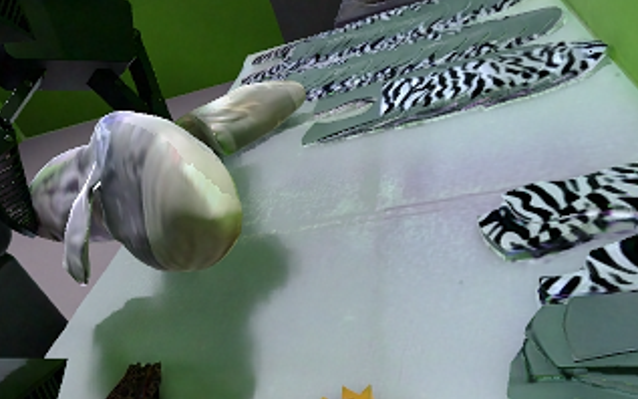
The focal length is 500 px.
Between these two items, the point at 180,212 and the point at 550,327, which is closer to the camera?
the point at 180,212

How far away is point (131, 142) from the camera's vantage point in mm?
207

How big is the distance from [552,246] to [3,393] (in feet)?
1.311

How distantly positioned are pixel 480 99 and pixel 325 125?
214 mm

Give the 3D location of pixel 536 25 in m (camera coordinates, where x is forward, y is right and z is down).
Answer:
(0.788, 0.323, -0.262)

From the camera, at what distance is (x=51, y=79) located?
306 mm

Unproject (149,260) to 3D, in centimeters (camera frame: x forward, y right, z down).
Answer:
(21.0, -7.4, 2.7)

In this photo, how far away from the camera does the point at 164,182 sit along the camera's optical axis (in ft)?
0.613

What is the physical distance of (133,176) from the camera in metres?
0.203

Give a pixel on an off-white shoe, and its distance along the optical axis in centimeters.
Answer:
(172, 194), 18.4 centimeters

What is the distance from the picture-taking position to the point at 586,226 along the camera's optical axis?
0.417m

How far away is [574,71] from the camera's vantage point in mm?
640

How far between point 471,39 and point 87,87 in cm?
64.3

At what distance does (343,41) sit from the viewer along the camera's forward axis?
0.999 m

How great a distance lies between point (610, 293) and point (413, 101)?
1.303 feet

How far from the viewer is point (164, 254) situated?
198 millimetres
